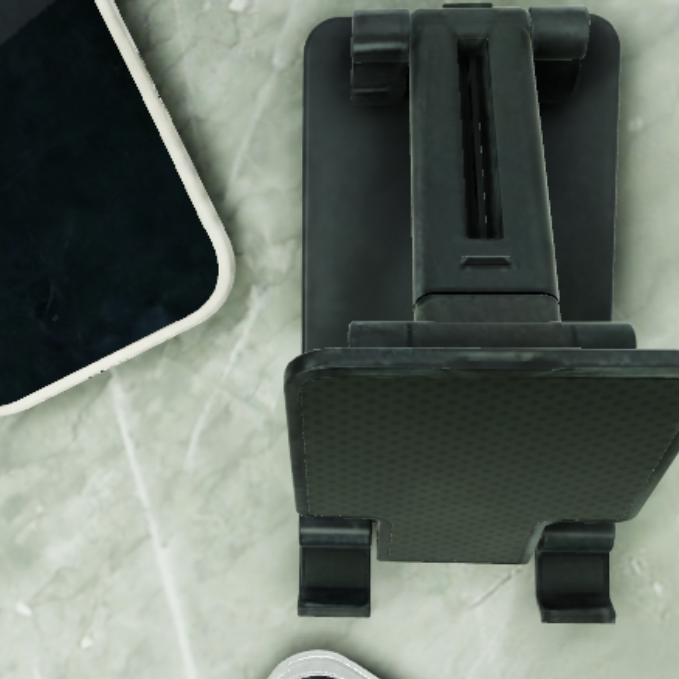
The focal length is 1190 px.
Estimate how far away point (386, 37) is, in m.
0.25
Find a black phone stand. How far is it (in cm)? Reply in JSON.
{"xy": [498, 225], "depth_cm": 22.1}
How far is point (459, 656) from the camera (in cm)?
29.0
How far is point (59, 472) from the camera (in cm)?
29.2
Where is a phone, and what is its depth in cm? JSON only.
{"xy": [36, 256], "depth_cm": 27.5}
